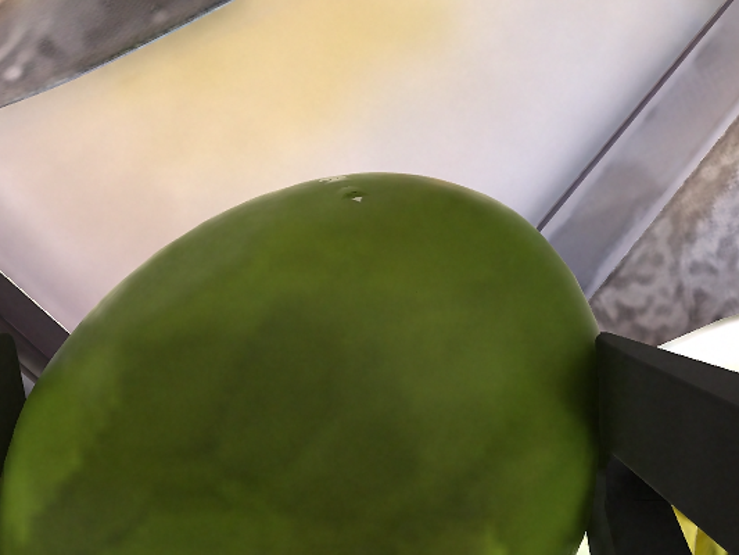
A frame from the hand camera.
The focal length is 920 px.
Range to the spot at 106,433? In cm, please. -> 7.7 centimeters
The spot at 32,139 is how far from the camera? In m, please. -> 0.270 meters
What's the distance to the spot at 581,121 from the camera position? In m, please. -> 0.274 meters
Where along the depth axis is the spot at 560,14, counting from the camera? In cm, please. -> 28.1 centimeters
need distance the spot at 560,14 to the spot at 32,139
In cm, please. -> 16.3 centimeters
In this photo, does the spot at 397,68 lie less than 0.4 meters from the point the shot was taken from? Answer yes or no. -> Yes
